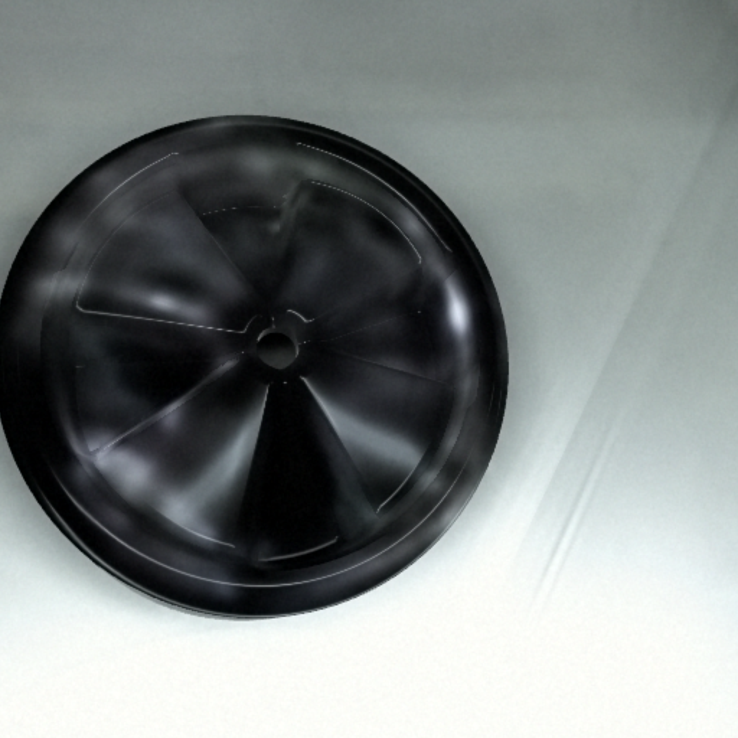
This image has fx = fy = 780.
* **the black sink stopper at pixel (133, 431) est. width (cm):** 8.6
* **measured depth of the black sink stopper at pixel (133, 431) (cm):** 12.9
